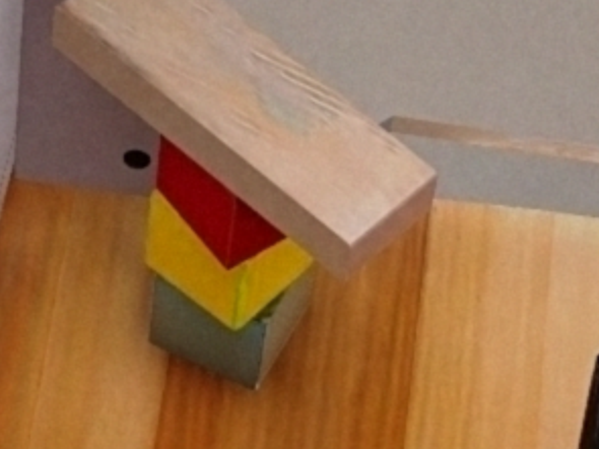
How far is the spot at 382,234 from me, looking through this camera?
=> approximately 88.9 cm
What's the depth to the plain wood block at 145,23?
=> approximately 90.9 cm
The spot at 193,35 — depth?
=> approximately 90.8 cm
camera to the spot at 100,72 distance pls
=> approximately 91.3 cm
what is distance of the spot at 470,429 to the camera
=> approximately 97.7 cm
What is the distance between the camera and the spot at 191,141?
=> approximately 90.1 cm
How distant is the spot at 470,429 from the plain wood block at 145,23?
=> approximately 13.8 cm
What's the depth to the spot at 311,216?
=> approximately 88.3 cm
